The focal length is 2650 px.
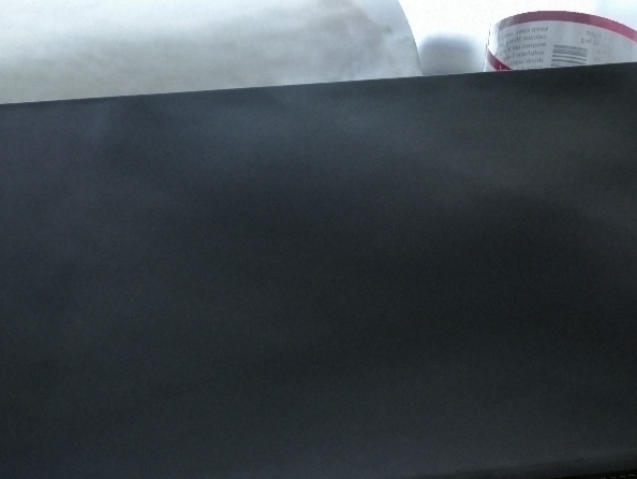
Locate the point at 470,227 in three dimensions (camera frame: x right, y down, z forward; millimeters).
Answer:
(42, -3, 726)

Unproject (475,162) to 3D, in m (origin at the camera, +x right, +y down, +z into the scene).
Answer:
(0.045, -0.022, 0.759)

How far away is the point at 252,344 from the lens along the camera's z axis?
0.666 meters

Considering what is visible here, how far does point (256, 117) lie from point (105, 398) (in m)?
0.155

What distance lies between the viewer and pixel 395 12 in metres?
1.065

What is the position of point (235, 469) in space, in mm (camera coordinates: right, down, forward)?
(-19, 54, 619)

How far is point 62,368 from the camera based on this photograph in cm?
64.9

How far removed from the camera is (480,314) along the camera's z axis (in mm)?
688

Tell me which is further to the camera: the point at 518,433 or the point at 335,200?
the point at 335,200

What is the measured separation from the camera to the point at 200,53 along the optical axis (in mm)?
1024

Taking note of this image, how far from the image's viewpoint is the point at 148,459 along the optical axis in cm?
62.0

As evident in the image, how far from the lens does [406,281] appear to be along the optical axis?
69.8 cm

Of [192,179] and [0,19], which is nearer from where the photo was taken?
[192,179]

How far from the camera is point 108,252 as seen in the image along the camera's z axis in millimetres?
699

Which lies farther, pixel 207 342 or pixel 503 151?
pixel 503 151

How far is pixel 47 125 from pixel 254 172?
0.063 metres

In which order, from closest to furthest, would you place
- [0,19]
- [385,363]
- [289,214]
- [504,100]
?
1. [385,363]
2. [289,214]
3. [504,100]
4. [0,19]

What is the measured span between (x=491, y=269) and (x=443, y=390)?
0.204 feet

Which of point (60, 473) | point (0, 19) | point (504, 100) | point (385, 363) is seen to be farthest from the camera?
point (0, 19)

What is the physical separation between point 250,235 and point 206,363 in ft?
0.213

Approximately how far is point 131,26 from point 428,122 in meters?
0.269

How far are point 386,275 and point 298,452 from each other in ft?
0.285

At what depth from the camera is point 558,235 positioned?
2.383 ft
